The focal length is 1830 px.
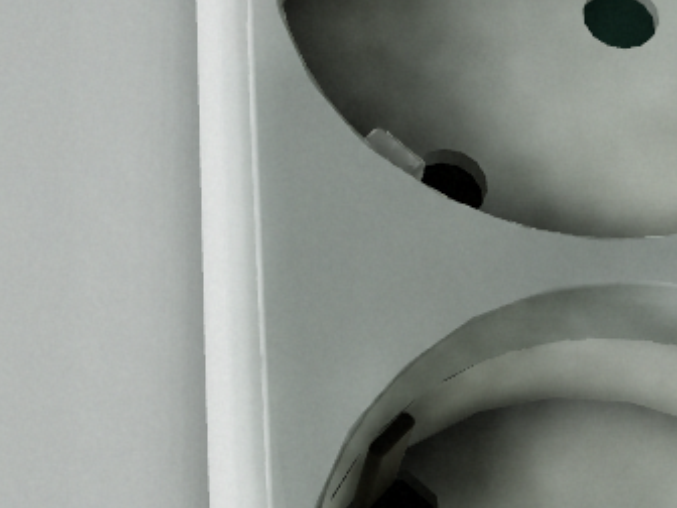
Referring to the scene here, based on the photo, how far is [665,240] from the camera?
108mm

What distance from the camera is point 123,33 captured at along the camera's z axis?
0.160 m

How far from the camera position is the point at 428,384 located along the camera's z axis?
0.109 meters

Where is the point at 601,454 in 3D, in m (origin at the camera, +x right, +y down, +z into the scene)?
(0.017, 0.013, 0.120)

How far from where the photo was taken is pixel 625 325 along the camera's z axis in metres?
0.111

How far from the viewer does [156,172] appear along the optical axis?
15.4cm

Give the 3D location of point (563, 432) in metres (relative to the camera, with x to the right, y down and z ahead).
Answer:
(0.015, 0.012, 0.120)

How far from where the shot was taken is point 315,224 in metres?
0.106

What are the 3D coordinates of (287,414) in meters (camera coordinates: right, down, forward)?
(-0.003, 0.009, 0.101)

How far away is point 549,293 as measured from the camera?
4.16 inches

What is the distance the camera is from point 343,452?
3.95 inches

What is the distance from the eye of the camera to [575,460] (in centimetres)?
12.0
